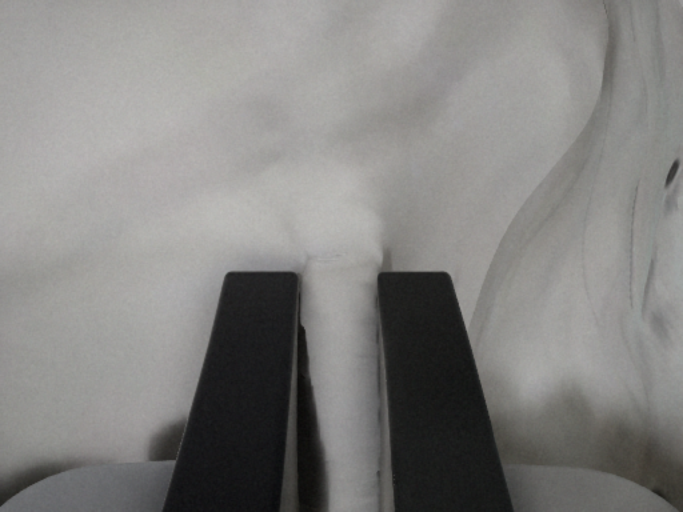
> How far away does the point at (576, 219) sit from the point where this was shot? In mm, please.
About 186 mm
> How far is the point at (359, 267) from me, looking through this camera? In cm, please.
About 7.7 cm
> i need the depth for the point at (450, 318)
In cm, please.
About 6.9 cm
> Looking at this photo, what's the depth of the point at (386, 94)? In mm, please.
About 97 mm
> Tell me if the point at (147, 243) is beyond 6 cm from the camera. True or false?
True
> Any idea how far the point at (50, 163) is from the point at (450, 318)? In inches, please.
About 1.6 in
